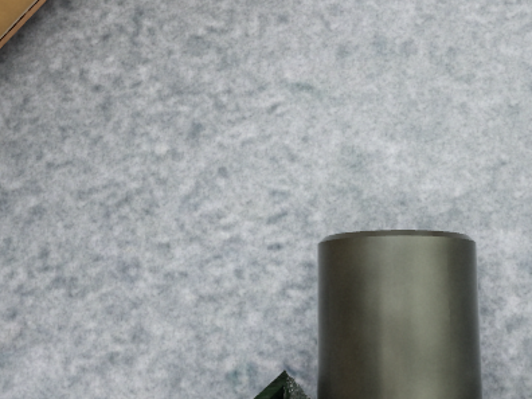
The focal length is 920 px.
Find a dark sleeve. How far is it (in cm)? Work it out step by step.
Location: (386, 347)
Endpoints: (317, 381), (481, 375)
Span in pixels = √((481 - 317)² + (381 - 375)²) = 164 px
True span ≈ 1.7 cm
Distance from the camera = focal length · true span / span in pixels = 920 · 1.7 / 164 = 9.5 cm
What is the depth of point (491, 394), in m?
0.123
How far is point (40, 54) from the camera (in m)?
0.152
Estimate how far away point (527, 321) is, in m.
0.125
